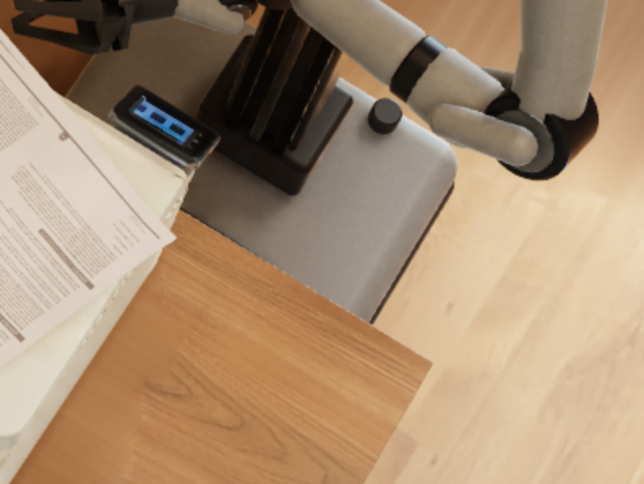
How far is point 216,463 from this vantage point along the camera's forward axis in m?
2.67

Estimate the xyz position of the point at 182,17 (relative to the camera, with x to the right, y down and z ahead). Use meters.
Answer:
(-0.127, -0.205, 2.472)

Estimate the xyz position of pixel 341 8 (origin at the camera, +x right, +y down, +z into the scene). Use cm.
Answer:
(1.8, -21.1, 246.4)

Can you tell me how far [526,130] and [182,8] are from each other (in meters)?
0.33

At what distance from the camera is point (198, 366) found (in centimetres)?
270.4

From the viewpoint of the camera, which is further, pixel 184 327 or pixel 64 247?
pixel 184 327

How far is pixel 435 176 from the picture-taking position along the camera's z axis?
135.93 inches

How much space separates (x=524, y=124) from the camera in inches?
94.32

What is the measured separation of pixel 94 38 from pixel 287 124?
779 millimetres

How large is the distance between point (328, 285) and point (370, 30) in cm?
93.8

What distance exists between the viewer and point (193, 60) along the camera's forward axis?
11.283 ft

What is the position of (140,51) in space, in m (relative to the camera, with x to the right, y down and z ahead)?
(-0.230, -0.241, 3.429)

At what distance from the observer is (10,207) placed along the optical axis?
2.38m

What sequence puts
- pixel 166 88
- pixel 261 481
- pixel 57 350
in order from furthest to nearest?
pixel 166 88 → pixel 261 481 → pixel 57 350

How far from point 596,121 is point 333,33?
252 millimetres

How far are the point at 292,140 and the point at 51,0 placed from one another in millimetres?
848

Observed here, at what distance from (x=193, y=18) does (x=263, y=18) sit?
0.63m

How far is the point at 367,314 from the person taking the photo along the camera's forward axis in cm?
337.8

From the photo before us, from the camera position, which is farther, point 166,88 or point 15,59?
point 166,88

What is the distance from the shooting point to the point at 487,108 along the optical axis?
7.932 ft

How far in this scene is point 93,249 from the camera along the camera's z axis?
2379mm

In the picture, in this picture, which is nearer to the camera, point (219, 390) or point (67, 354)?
point (67, 354)

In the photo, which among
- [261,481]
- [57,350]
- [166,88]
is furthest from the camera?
[166,88]
